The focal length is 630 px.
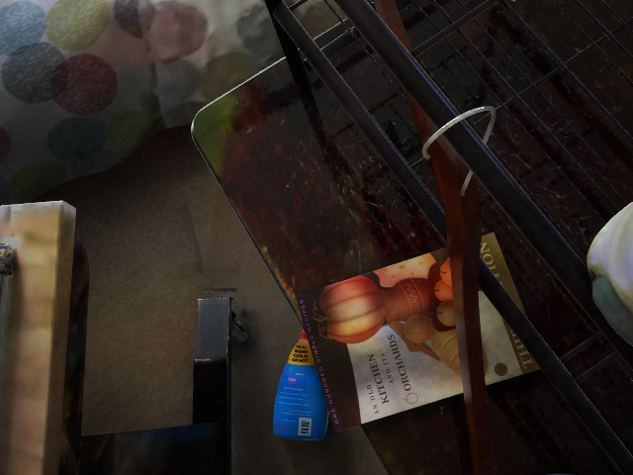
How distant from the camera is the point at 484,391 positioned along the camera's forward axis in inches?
18.40

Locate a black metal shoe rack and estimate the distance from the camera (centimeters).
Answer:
(385, 148), 51.7 centimeters

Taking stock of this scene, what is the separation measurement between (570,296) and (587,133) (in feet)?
0.559

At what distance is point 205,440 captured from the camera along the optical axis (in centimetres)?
116.9

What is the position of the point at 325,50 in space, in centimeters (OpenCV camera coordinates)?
(1.0, -20.1, 68.4)

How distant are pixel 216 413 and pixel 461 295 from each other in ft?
3.115

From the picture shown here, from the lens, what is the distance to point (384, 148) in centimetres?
51.7

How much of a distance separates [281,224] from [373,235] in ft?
0.322

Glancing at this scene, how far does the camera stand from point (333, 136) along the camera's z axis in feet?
2.258

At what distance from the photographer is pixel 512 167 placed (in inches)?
25.55

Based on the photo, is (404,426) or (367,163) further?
(367,163)

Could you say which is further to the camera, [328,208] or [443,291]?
[328,208]

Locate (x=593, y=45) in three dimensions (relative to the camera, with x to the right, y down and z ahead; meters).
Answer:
(0.227, -0.157, 0.518)

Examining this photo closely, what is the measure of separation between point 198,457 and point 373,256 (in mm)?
662

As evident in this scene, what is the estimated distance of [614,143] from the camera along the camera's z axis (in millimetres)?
639

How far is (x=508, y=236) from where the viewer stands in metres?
0.632

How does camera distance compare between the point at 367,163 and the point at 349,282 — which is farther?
the point at 367,163

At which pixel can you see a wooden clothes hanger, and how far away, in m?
[458,174], 0.412 m

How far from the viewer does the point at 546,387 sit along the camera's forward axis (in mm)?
591
